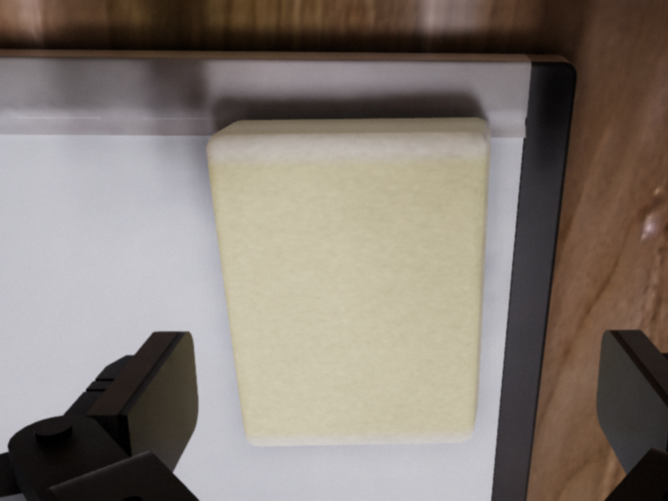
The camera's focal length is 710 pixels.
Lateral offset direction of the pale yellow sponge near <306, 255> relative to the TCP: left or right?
left
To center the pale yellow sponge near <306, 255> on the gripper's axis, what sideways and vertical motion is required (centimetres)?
2.4 cm to the left / 1.2 cm up
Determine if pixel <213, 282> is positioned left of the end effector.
yes
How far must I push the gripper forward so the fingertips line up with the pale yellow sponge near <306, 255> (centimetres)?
about 4.2 cm
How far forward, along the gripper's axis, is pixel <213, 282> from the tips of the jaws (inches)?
about 2.5 in
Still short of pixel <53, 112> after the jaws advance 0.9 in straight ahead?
yes
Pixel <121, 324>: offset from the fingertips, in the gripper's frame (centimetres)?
8.6 cm to the left / 1.8 cm down / 6.6 cm forward
